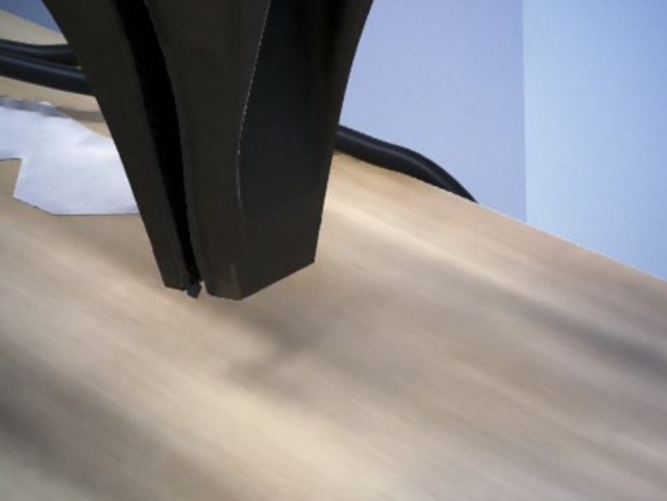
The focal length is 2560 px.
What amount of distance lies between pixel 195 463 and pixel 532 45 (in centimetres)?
155.5

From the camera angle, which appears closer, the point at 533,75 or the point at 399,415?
the point at 399,415

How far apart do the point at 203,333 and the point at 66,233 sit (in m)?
0.06

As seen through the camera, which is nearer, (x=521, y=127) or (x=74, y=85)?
(x=74, y=85)

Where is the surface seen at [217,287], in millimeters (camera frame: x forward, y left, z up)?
(417, 19, -6)

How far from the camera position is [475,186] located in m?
2.26

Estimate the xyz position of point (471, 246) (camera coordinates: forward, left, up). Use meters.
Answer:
(0.478, -0.026, 0.001)

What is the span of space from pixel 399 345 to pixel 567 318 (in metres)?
0.03

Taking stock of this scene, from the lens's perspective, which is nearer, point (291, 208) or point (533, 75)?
point (291, 208)

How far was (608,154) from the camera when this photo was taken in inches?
74.34

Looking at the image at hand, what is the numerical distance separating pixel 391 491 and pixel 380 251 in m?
0.10

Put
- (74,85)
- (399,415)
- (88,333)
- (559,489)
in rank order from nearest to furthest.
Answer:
1. (559,489)
2. (399,415)
3. (88,333)
4. (74,85)

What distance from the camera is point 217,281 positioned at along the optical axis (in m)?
0.42

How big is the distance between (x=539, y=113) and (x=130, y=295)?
4.923ft

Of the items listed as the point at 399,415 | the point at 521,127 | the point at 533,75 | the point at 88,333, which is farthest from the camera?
the point at 521,127

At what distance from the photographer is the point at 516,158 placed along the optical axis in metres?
2.19

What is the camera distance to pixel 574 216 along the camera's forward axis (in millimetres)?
1942

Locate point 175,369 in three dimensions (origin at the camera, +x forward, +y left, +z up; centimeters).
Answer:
(43.3, 2.7, -2.0)

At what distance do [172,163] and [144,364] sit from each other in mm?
42

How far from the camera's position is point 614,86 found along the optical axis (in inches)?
73.33

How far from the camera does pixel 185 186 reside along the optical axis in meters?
0.41

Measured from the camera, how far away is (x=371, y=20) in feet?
7.65

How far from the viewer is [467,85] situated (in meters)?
2.23
